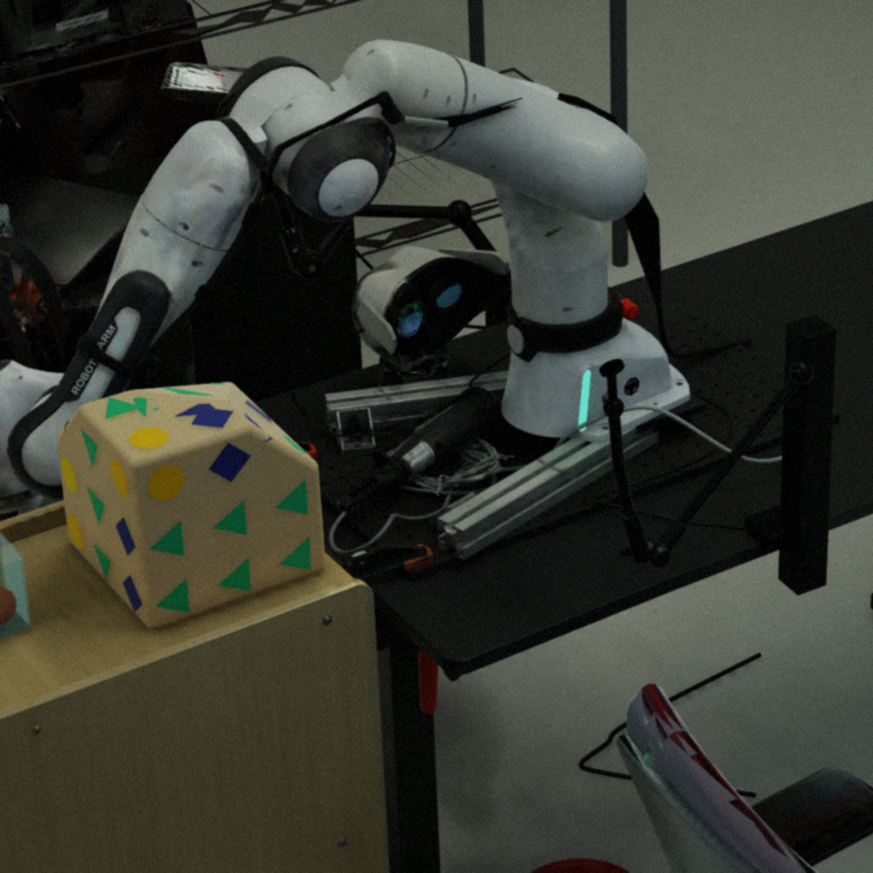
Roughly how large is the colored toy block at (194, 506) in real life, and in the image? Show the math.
Actual span ≈ 20.5 cm
Edges: (153, 388), (229, 603)
Span in the image = sqrt((229 - 153)^2 + (603 - 388)^2) = 228 px
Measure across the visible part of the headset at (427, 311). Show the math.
Actual span ≈ 17.7 cm
Edges: (353, 321), (496, 303)
Span in the image = sqrt((496 - 353)^2 + (321 - 303)^2) = 144 px
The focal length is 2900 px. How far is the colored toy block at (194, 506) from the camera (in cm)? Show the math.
Depth = focal length * actual span / span in the image = 2900 * 20.5 / 228 = 260.7 cm
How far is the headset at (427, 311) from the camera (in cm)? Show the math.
Depth = focal length * actual span / span in the image = 2900 * 17.7 / 144 = 356.5 cm
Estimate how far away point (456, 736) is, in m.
4.104
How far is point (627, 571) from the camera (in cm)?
319.3
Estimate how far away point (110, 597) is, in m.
2.628
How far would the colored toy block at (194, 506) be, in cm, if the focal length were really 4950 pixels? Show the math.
Depth = focal length * actual span / span in the image = 4950 * 20.5 / 228 = 445.1 cm
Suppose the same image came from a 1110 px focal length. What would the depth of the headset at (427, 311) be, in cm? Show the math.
Depth = focal length * actual span / span in the image = 1110 * 17.7 / 144 = 136.4 cm
